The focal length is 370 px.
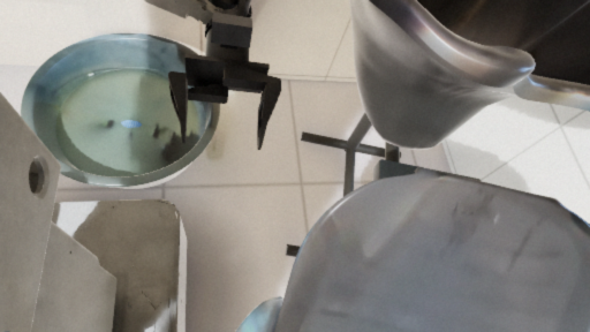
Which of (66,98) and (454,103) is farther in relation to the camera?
(66,98)

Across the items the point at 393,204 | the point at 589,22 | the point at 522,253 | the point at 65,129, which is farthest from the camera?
the point at 65,129

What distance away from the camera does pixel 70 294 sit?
48.1 cm

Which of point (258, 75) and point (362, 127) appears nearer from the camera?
point (258, 75)

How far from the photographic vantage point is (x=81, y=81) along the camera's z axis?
3.558 ft

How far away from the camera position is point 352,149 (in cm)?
121.8

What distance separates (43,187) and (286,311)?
32.4 centimetres

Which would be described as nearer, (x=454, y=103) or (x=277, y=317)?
(x=277, y=317)

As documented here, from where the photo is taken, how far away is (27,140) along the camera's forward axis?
256 millimetres

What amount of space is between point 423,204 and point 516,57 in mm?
220

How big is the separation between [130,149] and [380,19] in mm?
827

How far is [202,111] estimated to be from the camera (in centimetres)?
112.2

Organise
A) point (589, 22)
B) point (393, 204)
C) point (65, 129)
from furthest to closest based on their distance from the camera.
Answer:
1. point (65, 129)
2. point (589, 22)
3. point (393, 204)

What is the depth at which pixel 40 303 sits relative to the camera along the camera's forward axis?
1.313ft

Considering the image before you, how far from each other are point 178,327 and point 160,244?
167mm

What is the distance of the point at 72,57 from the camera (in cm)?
102.8

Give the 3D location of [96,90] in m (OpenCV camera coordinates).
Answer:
(-0.581, -0.221, 1.088)

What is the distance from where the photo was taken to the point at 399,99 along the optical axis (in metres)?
0.68

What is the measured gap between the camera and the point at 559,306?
50.8 centimetres

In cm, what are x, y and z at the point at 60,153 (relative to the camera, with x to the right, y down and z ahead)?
(-60.6, -3.1, 96.2)

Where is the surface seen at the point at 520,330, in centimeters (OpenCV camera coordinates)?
(31.7, 23.1, 52.3)

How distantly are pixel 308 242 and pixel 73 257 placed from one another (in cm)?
31.2

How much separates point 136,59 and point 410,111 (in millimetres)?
850
